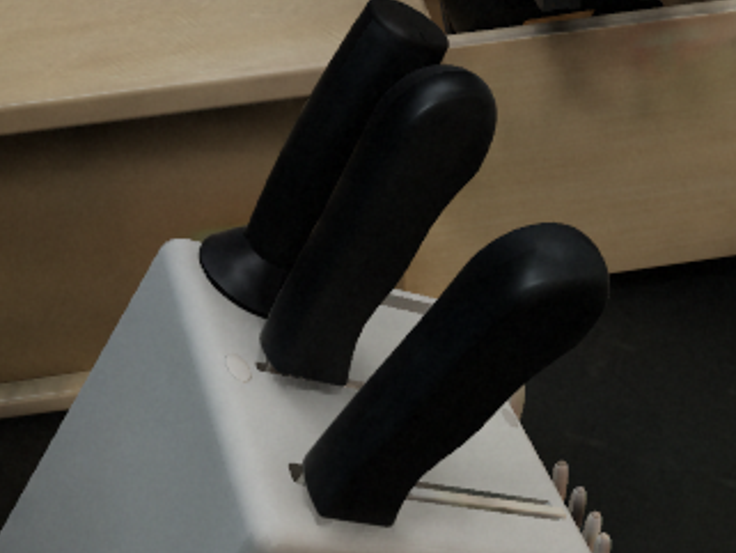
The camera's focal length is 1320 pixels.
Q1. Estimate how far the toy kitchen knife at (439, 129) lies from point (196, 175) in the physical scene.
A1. Approx. 6.2 inches.

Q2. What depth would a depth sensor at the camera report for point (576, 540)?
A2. Approx. 8.6 inches.

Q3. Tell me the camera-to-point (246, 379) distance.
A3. Approx. 8.2 inches.

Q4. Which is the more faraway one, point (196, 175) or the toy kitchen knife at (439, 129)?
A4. Point (196, 175).

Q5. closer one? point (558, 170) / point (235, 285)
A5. Point (235, 285).

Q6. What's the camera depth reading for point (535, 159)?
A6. Approx. 14.6 inches.

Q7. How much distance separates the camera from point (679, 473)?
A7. Approx. 14.2 inches.

